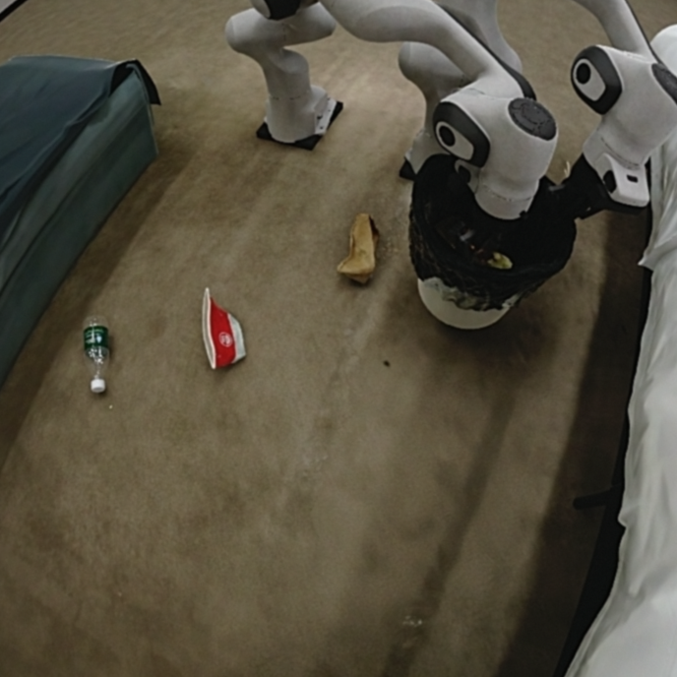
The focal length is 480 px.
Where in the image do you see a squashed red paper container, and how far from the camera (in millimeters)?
(218, 342), 955 millimeters

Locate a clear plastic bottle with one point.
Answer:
[91,326]

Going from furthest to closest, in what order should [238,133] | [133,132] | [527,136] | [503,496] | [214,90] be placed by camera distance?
[214,90] → [238,133] → [133,132] → [503,496] → [527,136]

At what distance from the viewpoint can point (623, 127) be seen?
20.47 inches

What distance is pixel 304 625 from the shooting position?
78.1 centimetres

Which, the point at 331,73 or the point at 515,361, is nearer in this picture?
the point at 515,361

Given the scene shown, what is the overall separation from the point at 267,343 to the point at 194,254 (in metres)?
0.31

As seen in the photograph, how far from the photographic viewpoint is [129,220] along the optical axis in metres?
1.18

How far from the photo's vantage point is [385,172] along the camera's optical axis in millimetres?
1198

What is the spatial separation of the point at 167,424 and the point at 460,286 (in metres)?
0.64

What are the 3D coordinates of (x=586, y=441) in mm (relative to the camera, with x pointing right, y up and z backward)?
(522, -208, -897)

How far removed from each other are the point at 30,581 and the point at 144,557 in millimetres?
314

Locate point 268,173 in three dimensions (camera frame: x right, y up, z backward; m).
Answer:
(-0.188, 0.436, -1.212)

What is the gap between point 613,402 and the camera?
92.8cm

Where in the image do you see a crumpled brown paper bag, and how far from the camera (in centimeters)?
(369,234), 103.3 centimeters

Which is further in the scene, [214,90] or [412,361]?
[214,90]

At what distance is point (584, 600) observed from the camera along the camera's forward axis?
1.912 feet

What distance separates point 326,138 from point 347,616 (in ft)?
3.84

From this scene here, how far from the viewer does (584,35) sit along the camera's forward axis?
1543mm

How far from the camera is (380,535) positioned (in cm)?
84.5
